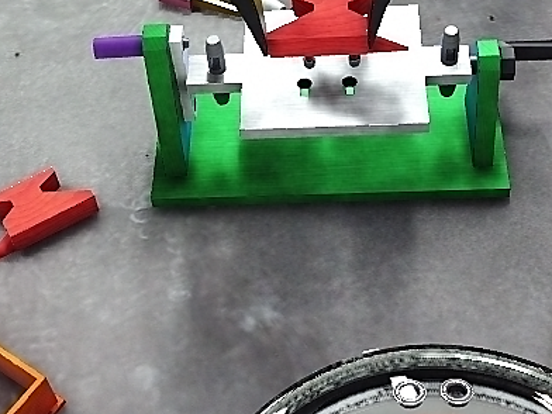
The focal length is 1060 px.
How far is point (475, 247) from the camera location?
71.9cm

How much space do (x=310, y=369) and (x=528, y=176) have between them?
0.705 ft

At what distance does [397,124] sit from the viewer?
2.208 feet

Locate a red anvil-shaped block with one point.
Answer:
[341, 16]

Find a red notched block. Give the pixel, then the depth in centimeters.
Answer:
(27, 200), 74.7 centimeters

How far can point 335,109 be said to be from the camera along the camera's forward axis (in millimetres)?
684

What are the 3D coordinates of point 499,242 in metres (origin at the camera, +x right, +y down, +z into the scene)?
(0.151, 0.024, 0.719)

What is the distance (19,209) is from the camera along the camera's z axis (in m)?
0.743

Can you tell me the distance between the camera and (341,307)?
698 millimetres

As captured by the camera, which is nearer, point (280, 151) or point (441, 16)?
point (280, 151)

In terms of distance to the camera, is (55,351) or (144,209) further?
(144,209)

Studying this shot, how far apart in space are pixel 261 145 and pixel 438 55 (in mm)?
147

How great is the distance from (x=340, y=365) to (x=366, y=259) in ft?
0.695

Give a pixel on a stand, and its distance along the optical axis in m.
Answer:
[292,121], 0.680 m

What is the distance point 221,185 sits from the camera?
0.751 meters

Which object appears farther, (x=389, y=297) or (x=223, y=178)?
(x=223, y=178)

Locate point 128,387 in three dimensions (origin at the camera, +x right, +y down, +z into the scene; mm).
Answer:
(-93, 114, 674)

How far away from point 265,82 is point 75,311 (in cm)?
19.9

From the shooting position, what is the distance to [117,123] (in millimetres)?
809

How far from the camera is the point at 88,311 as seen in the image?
0.710m
